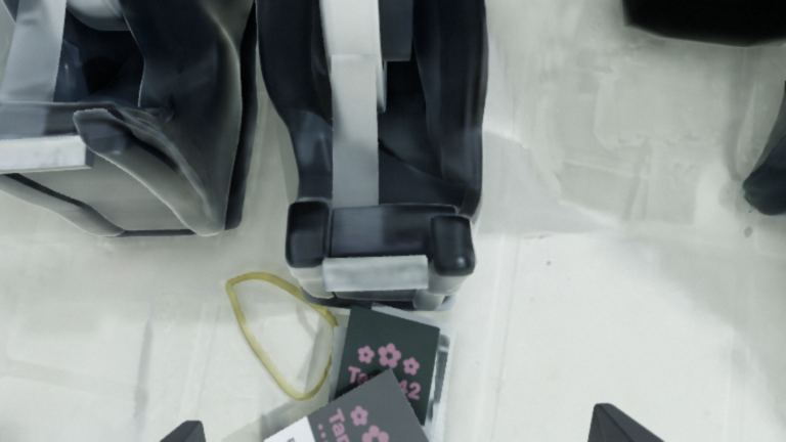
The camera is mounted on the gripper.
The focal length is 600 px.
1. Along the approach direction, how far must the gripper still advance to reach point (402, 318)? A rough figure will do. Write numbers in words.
five inches
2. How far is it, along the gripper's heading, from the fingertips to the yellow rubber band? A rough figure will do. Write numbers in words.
five inches
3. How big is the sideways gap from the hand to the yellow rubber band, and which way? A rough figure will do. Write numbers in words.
left two inches
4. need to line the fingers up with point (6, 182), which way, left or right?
left
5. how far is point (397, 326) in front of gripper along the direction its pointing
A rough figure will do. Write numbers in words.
five inches
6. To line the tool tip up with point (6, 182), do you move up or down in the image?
up
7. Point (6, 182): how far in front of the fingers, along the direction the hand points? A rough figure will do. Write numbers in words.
three inches
